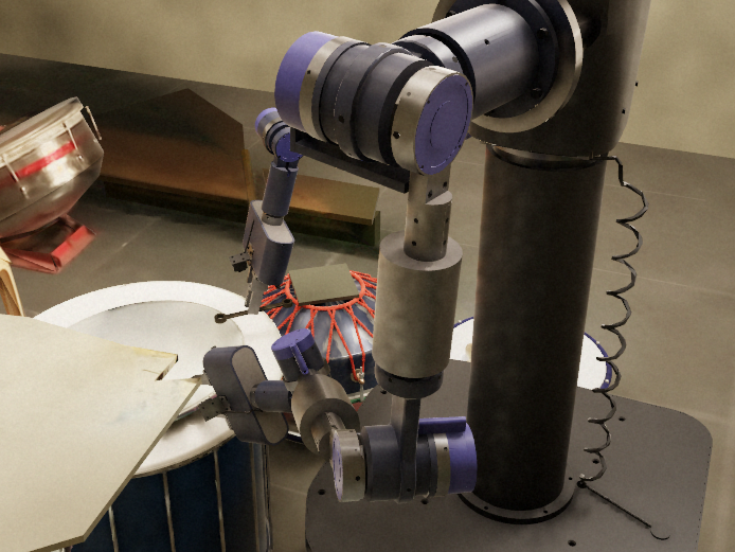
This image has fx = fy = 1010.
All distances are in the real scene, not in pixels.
Prompt: how far between the spot at pixel (533, 184) and the spot at pixel (380, 533)
Response: About 0.59 m

Prompt: For this image, is the camera closer to the spot at pixel (671, 449) or not, when compared with the spot at pixel (490, 198)?
Response: No

Prompt: Does the spot at pixel (380, 533) fall at a range of less than 0.8 m from the camera?
Response: No

Prompt: Which sits closer to the camera, the spot at pixel (529, 155) or the spot at pixel (120, 443), in this frame?
Response: The spot at pixel (120, 443)

Prompt: How far is the spot at pixel (533, 184) from me, looking through this camera?
Response: About 1.28 m

Prompt: What depth would a depth sensor at the camera report for the spot at pixel (168, 286)?
Response: About 1.99 m

Prompt: From the spot at pixel (529, 155), how far is the spot at pixel (490, 198)?
Response: About 0.10 m

